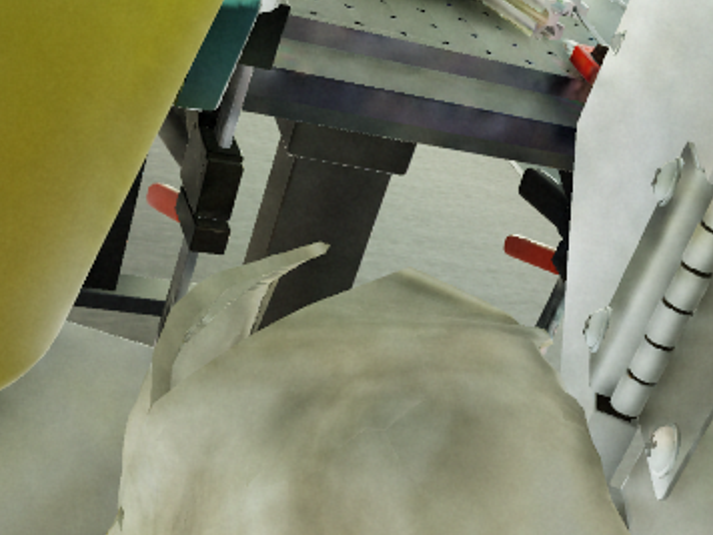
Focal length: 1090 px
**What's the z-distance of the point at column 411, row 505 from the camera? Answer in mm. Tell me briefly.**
76 mm.

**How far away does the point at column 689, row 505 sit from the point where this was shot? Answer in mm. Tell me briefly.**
Around 163 mm.

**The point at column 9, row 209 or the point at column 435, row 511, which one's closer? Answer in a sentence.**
It's the point at column 435, row 511.

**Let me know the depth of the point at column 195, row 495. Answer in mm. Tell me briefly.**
Maybe 98 mm.

